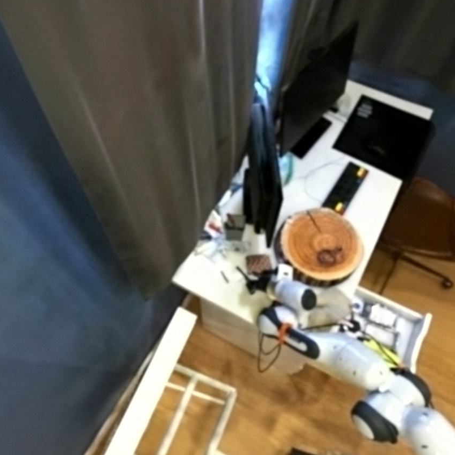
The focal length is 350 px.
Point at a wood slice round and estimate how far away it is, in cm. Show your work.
Pixel: (303, 251)
Opposite edges: (283, 221), (352, 273)
Apparent size = √((352 − 283)² + (273 − 221)²) = 86 px
True size ≈ 35.1 cm
Distance from the camera = focal length × true size / apparent size = 350 × 35.1 / 86 = 142.8 cm
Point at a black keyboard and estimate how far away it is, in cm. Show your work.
Pixel: (347, 183)
Opposite edges: (335, 183), (355, 194)
Apparent size = √((355 − 335)² + (194 − 183)²) = 23 px
True size ≈ 10.3 cm
Distance from the camera = focal length × true size / apparent size = 350 × 10.3 / 23 = 156.7 cm
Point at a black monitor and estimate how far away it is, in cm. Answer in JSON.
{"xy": [300, 115], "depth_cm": 157.2}
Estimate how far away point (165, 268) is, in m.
1.227
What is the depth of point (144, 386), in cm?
45.9
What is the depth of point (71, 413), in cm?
142.9
